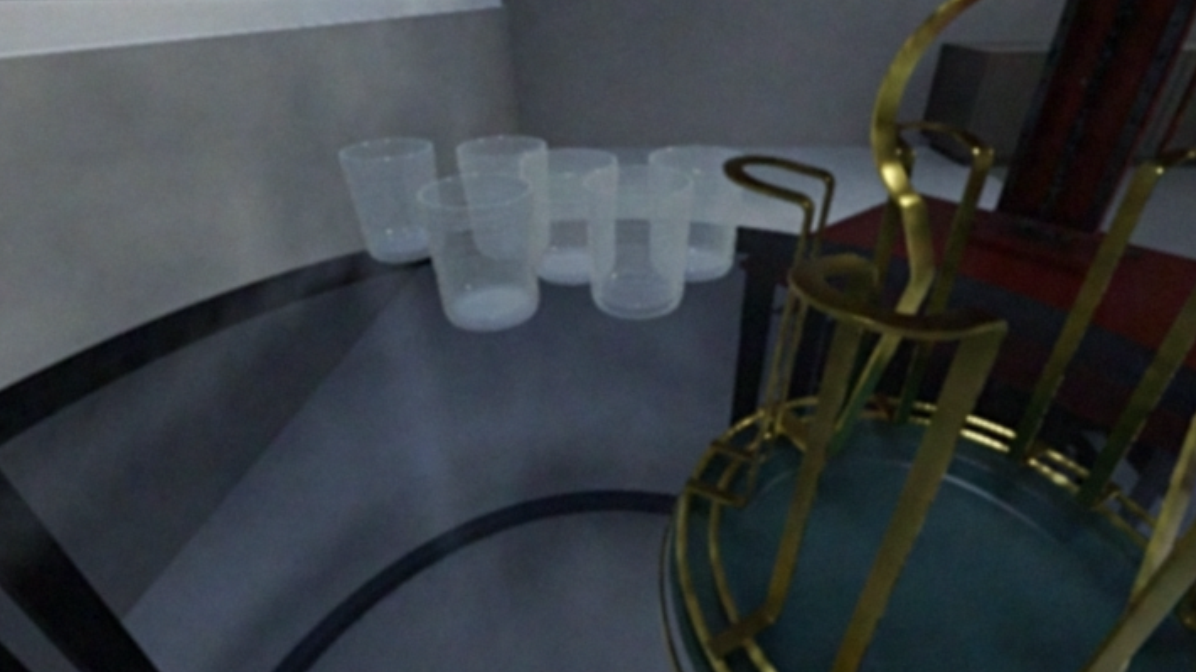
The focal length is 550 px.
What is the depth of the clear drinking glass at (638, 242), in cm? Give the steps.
Physical size ≈ 12.0 cm
Edges: (638, 165), (638, 320)
Size in pixels = 320 − 165 = 155 px
Distance from the camera = focal length × physical size / size in pixels = 550 × 12.0 / 155 = 42.6 cm
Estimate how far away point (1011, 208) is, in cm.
93.1
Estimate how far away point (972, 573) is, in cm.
21.9
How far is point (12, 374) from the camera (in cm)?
55.1
